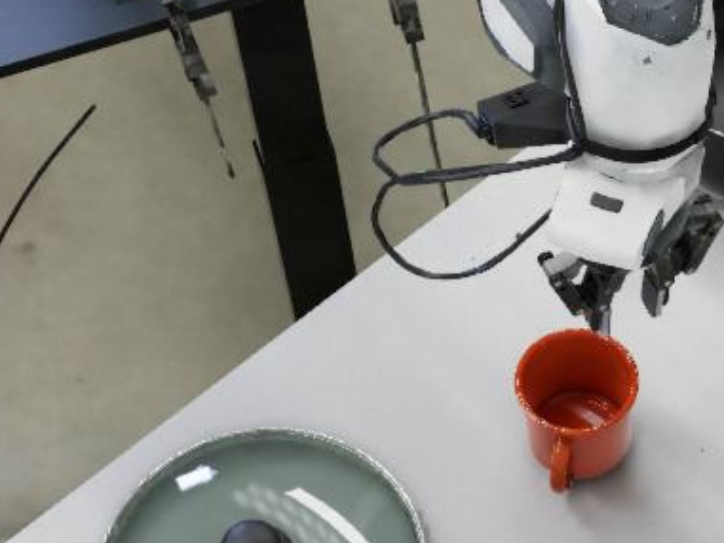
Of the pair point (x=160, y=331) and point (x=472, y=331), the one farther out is point (x=160, y=331).
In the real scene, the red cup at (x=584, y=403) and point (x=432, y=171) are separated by 31 centimetres, point to point.
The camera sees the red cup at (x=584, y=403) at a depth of 172 centimetres.
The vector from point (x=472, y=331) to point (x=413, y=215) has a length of 121 centimetres.
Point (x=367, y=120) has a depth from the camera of 308 centimetres.
